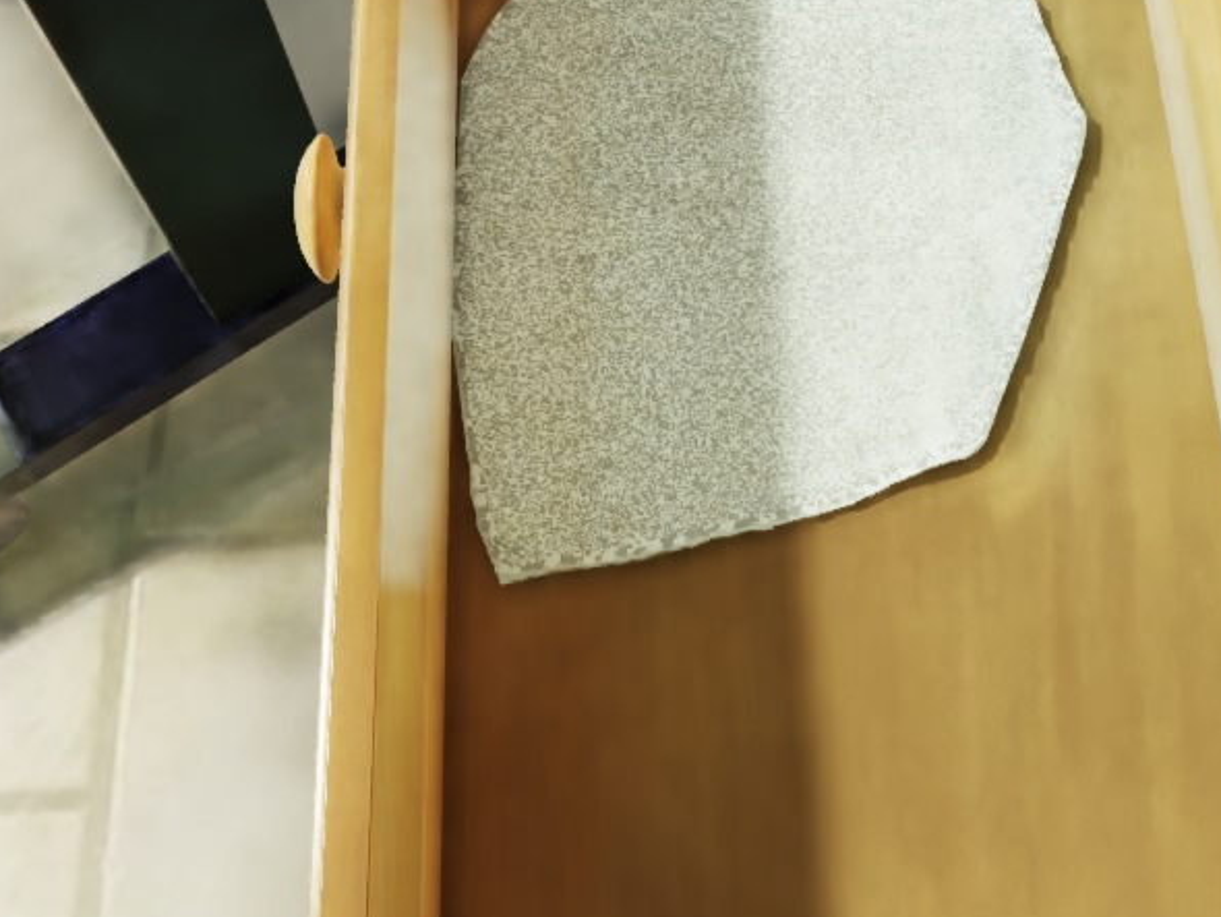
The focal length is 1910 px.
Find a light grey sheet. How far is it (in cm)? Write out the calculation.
Pixel: (715, 251)
Opposite edges: (453, 286), (1081, 149)
Apparent size = √((1081 - 453)² + (286 - 149)²) = 643 px
Actual size ≈ 22.2 cm
Depth = focal length × actual size / apparent size = 1910 × 22.2 / 643 = 65.9 cm
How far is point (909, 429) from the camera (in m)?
0.623
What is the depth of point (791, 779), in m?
0.571
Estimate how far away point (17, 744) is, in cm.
116.7
